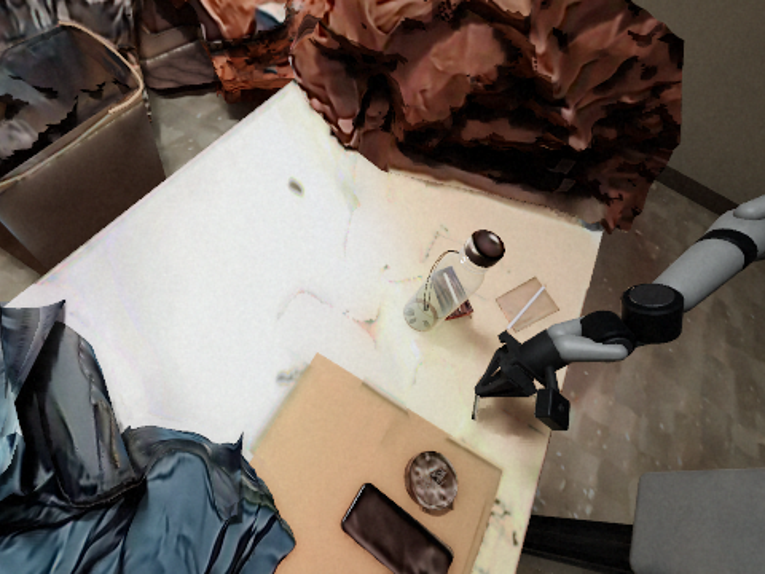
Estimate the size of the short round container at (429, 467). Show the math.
Actual span: about 8.5 cm
Edges: (405, 480), (457, 480)
Apparent span = 457 - 405 = 52 px
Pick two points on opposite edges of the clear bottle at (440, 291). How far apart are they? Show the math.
Actual span: about 7.0 cm
Edges: (426, 279), (459, 306)
Apparent span = sqrt((459 - 426)^2 + (306 - 279)^2) = 43 px
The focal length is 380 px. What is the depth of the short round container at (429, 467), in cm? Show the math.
Depth = focal length * actual span / apparent span = 380 * 8.5 / 52 = 62.1 cm
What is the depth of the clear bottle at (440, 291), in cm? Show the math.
Depth = focal length * actual span / apparent span = 380 * 7.0 / 43 = 61.9 cm
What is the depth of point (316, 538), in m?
0.56
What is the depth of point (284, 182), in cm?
85.4
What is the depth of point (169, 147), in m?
1.98
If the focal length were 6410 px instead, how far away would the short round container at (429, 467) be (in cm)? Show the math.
Depth = focal length * actual span / apparent span = 6410 * 8.5 / 52 = 1047.8 cm
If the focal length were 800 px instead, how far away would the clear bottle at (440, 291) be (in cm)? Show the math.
Depth = focal length * actual span / apparent span = 800 * 7.0 / 43 = 130.2 cm
